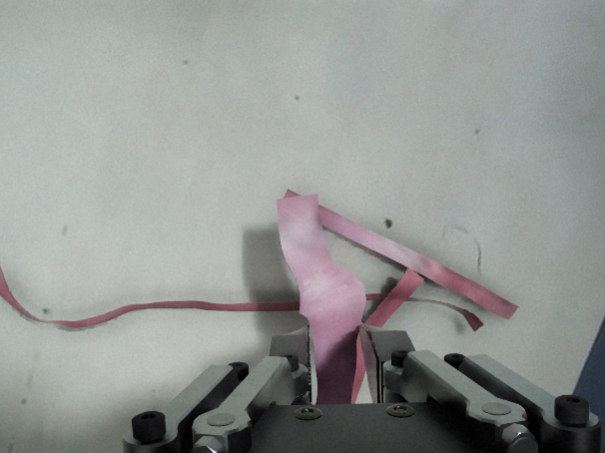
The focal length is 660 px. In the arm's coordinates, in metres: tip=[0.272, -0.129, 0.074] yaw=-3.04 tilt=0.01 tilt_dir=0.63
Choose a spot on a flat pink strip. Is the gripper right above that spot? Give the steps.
Flat pink strip: at (507, 309)
Where the gripper would land: (331, 302)
Gap right in the picture: about 0.074 m
Gap up in the picture: about -0.007 m
Picture right, in the arm's axes = (cos(yaw), sin(yaw)) = (cos(-3.04), sin(-3.04)) = (-0.995, -0.101)
Picture up, in the arm's axes = (-sin(yaw), cos(yaw)) = (0.101, -0.995)
Move = gap right * picture right + gap up * picture up = 0.074 * (-0.995, -0.101) + (-0.007) * (0.101, -0.995) = (-0.074, -0.001) m
New position = tip + move = (0.272, -0.129) + (-0.074, -0.001) = (0.198, -0.130) m
Distance to move = sqrt((-0.074)^2 + (-0.001)^2) = 0.074 m
Lined up (within 0.02 m)? 0.074 >= 0.02, so no
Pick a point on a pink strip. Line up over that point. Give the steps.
Pink strip: at (204, 305)
Where the gripper would land: (331, 302)
Gap right in the picture: about -0.053 m
Gap up in the picture: about 0.000 m
Picture right, in the arm's axes = (cos(yaw), sin(yaw)) = (cos(-3.04), sin(-3.04)) = (-0.995, -0.101)
Picture up, in the arm's axes = (-sin(yaw), cos(yaw)) = (0.101, -0.995)
Move = gap right * picture right + gap up * picture up = -0.053 * (-0.995, -0.101) + 0.000 * (0.101, -0.995) = (0.053, 0.005) m
New position = tip + move = (0.272, -0.129) + (0.053, 0.005) = (0.325, -0.124) m
Distance to move = sqrt(0.053^2 + 0.005^2) = 0.053 m
Lined up to begin with (within 0.02 m)? 0.053 >= 0.02, so no
